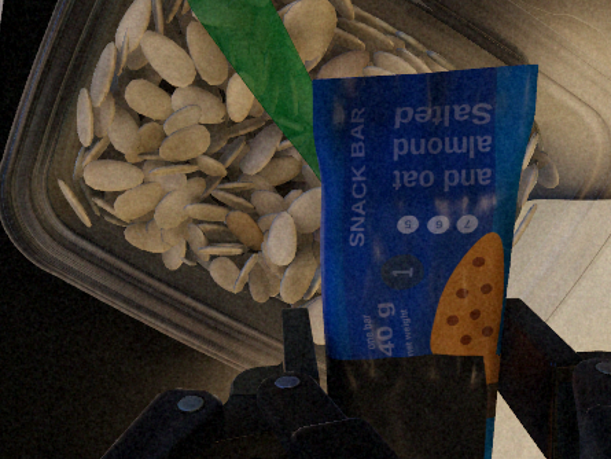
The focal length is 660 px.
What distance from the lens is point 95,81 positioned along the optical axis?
221 mm

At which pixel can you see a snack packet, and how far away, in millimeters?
(413, 140), 147 millimeters

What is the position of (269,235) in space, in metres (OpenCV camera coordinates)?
(-0.013, 0.003, 0.236)

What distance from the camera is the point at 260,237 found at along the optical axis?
24.0 centimetres

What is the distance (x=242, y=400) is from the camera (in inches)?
5.06

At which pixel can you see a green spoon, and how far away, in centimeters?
(228, 15), 21.7 centimeters

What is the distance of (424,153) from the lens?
0.480ft

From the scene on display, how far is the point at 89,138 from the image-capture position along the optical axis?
22.2cm

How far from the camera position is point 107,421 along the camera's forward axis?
310 millimetres

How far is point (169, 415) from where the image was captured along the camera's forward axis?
0.111 meters

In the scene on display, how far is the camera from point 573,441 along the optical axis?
130 mm
